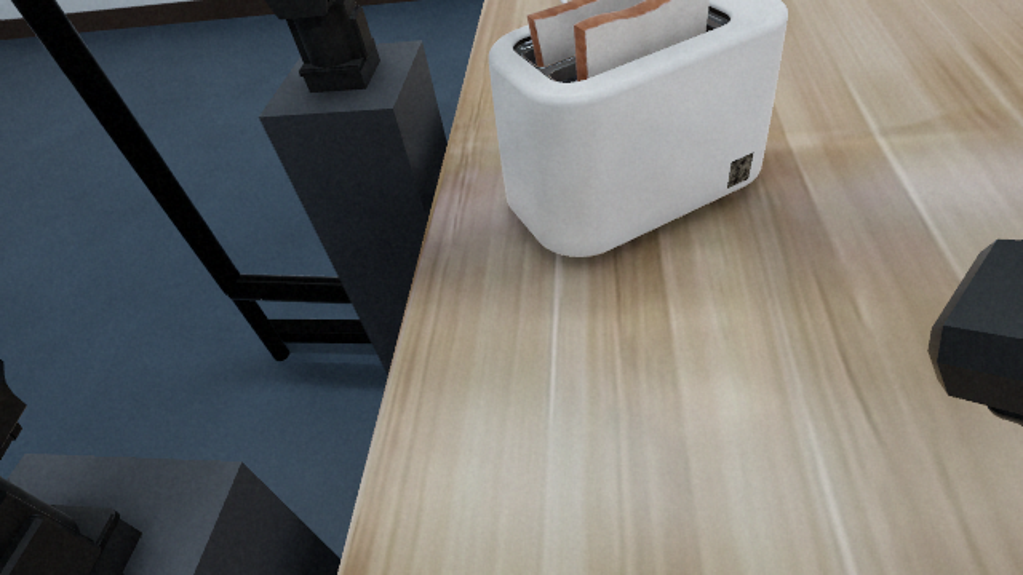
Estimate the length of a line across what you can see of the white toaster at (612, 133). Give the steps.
Physical size ≈ 21.9 cm
Edge pixels: (499, 149), (771, 111)
Size in pixels = √((771 - 499)² + (149 - 111)²) = 275 px
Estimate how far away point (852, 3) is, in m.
0.73
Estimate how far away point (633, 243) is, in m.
0.50
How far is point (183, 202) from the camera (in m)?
1.09
